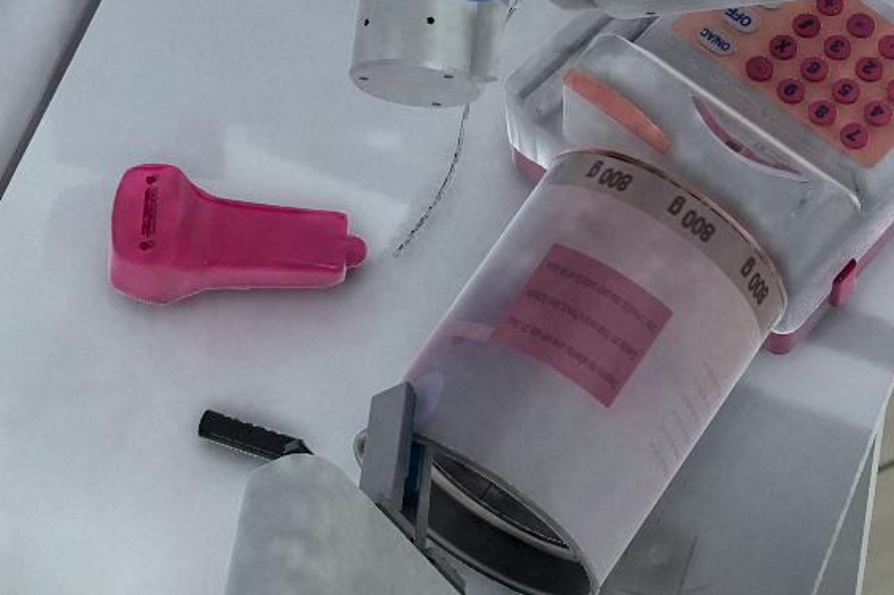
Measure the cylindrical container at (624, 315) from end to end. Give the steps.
Real size ≈ 20.8 cm
Edge pixels: (452, 556), (695, 191)
Apparent size = √((695 - 452)² + (556 - 191)²) = 438 px
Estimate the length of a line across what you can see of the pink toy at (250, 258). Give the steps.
Real size ≈ 11.2 cm
Edge pixels: (111, 220), (337, 283)
Apparent size = √((337 - 111)² + (283 - 220)²) = 235 px
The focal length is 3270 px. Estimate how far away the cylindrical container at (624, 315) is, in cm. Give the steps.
Distance from the camera = focal length × real size / apparent size = 3270 × 20.8 / 438 = 155.3 cm
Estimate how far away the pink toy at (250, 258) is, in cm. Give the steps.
Distance from the camera = focal length × real size / apparent size = 3270 × 11.2 / 235 = 155.8 cm
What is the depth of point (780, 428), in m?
1.536
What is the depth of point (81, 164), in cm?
161.2
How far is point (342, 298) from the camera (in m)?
1.575
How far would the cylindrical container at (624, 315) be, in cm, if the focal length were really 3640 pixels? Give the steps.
Distance from the camera = focal length × real size / apparent size = 3640 × 20.8 / 438 = 172.9 cm
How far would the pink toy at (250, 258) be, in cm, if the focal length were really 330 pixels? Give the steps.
Distance from the camera = focal length × real size / apparent size = 330 × 11.2 / 235 = 15.7 cm
